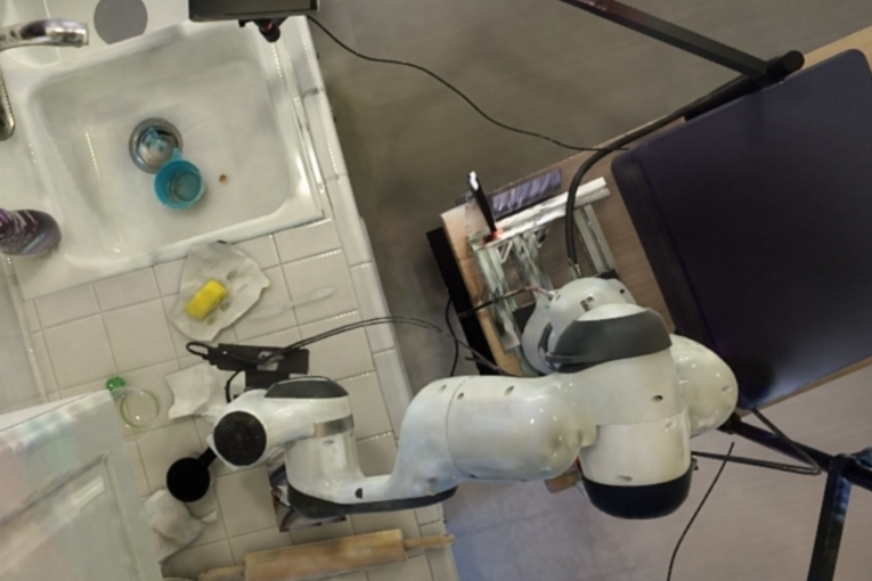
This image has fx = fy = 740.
The camera is separated from the wax paper at <220, 253> by 1.29 metres.
The z-distance from the camera to the wooden rolling pin at <280, 569> is 1.26 metres.
The purple-grey rectangular block at <531, 193> is at a depth of 1.38 metres.
